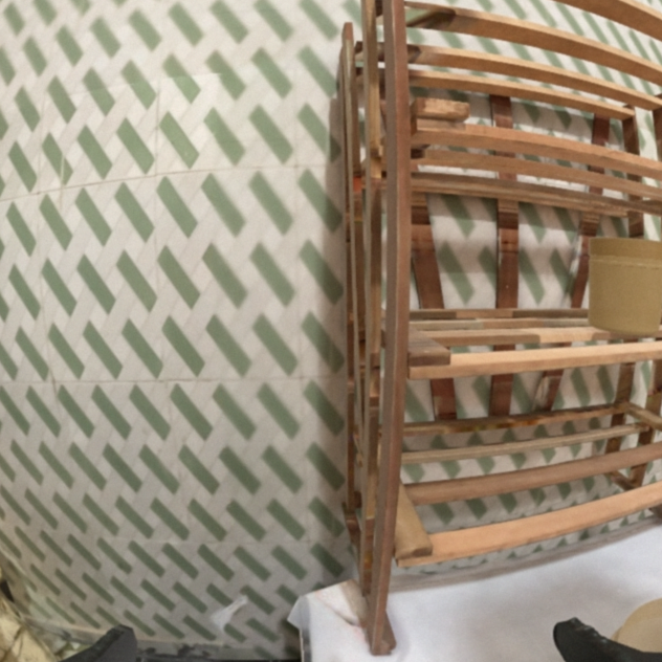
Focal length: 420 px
**Question:** What's the camera depth reading for pixel (639, 102)?
A) 281 millimeters B) 1383 millimeters C) 813 millimeters D) 478 millimeters
**Answer:** D)

**Question:** Need to know if the wooden shelf rack located at (401, 139) is further from the camera than the small tan container located at (622, 310).
A) Yes B) No
**Answer:** B)

**Question:** Compute the depth of pixel (596, 153) in camera coordinates.
A) 163 millimeters B) 464 millimeters C) 275 millimeters
**Answer:** C)

**Question:** Tell me how far into the scene pixel (372, 607) sits, measured from the camera.
A) 180 millimeters B) 358 millimeters C) 1413 millimeters D) 711 millimeters
**Answer:** B)

**Question:** How far are the wooden shelf rack located at (401, 139) and the small tan container located at (622, 310) from each other?
A) 1219 millimeters B) 626 millimeters C) 321 millimeters
**Answer:** C)

